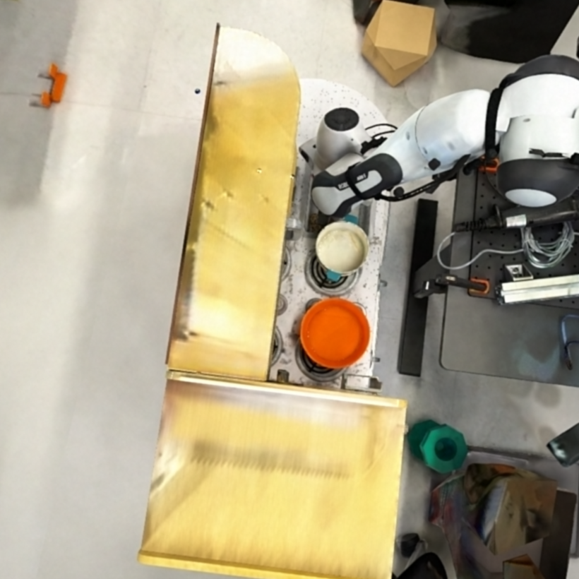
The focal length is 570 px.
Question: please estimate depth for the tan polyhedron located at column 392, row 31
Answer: 1.91 meters

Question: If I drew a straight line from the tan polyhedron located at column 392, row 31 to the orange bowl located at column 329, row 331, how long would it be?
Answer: 1.15 meters

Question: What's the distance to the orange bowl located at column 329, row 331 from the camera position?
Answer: 1.34 meters

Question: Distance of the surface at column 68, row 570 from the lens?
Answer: 1.81 meters

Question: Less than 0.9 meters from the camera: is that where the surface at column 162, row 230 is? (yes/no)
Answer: no

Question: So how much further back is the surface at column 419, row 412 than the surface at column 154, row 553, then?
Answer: 1.03 meters

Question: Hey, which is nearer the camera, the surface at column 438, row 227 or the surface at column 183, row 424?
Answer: the surface at column 183, row 424

